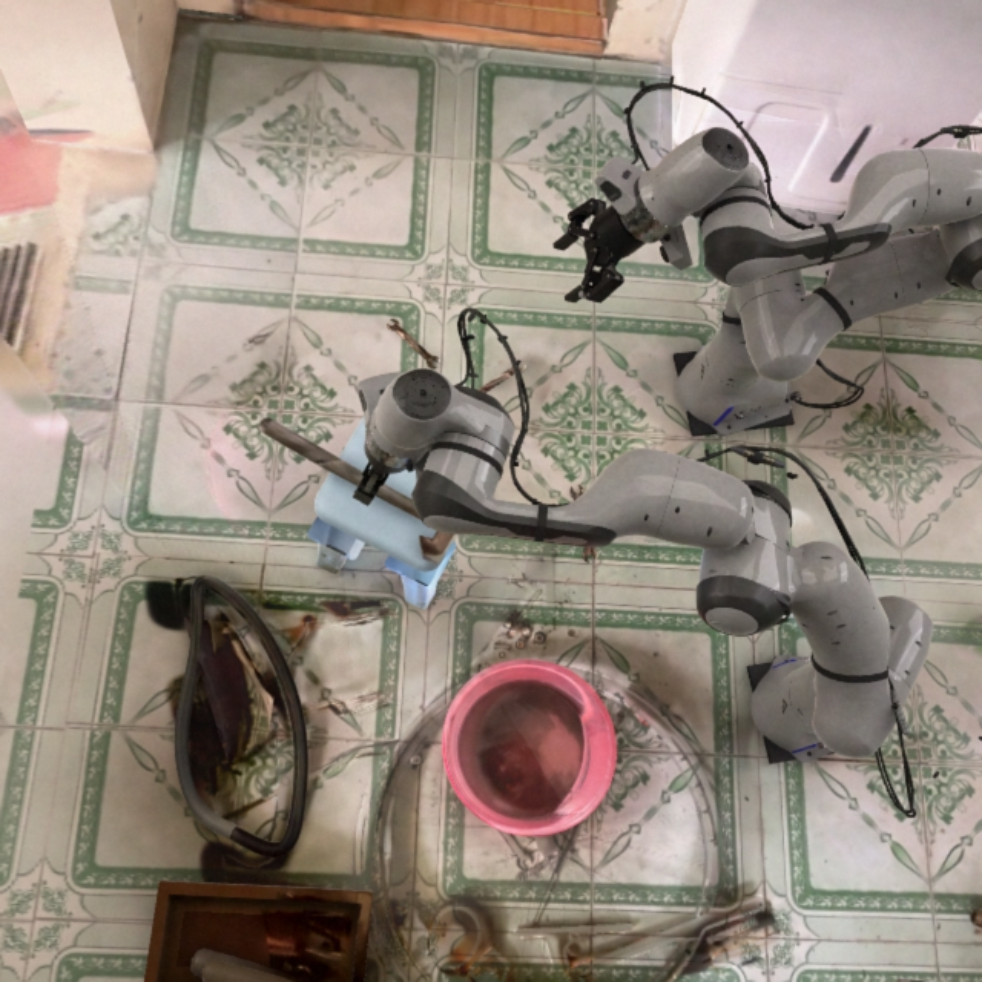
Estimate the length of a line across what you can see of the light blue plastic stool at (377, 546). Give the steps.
Actual span ≈ 22.6 cm
Edge pixels: (316, 514), (438, 579)
Span in the image = sqrt((438 - 316)^2 + (579 - 514)^2) = 138 px
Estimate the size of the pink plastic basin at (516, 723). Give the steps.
Actual span ≈ 27.8 cm
Edge pixels: (529, 659), (529, 836)
Span in the image = 836 - 659 = 177 px
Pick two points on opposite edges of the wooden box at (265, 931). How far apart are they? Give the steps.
Actual span ≈ 32.1 cm
Edge pixels: (152, 931), (369, 931)
Span in the image = 369 - 152 = 217 px
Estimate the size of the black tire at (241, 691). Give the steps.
Actual span ≈ 40.3 cm
Edge pixels: (241, 595), (241, 846)
Span in the image = 846 - 595 = 251 px
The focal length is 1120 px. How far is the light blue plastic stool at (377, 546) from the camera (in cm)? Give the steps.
Distance from the camera = focal length * actual span / span in the image = 1120 * 22.6 / 138 = 183.4 cm
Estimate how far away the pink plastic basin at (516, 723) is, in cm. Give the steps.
Distance from the camera = focal length * actual span / span in the image = 1120 * 27.8 / 177 = 175.9 cm
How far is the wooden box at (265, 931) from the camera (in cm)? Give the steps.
Distance from the camera = focal length * actual span / span in the image = 1120 * 32.1 / 217 = 165.7 cm
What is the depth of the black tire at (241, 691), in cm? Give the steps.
Distance from the camera = focal length * actual span / span in the image = 1120 * 40.3 / 251 = 179.8 cm
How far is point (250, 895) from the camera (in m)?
1.684
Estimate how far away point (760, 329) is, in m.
1.772
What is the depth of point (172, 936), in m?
1.681
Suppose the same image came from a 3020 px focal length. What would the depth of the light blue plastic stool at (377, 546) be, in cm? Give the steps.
Distance from the camera = focal length * actual span / span in the image = 3020 * 22.6 / 138 = 494.6 cm
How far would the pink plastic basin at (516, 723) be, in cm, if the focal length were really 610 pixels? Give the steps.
Distance from the camera = focal length * actual span / span in the image = 610 * 27.8 / 177 = 95.8 cm
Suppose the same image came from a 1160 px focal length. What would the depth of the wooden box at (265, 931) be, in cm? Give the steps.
Distance from the camera = focal length * actual span / span in the image = 1160 * 32.1 / 217 = 171.6 cm
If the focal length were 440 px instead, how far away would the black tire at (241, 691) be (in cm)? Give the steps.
Distance from the camera = focal length * actual span / span in the image = 440 * 40.3 / 251 = 70.6 cm
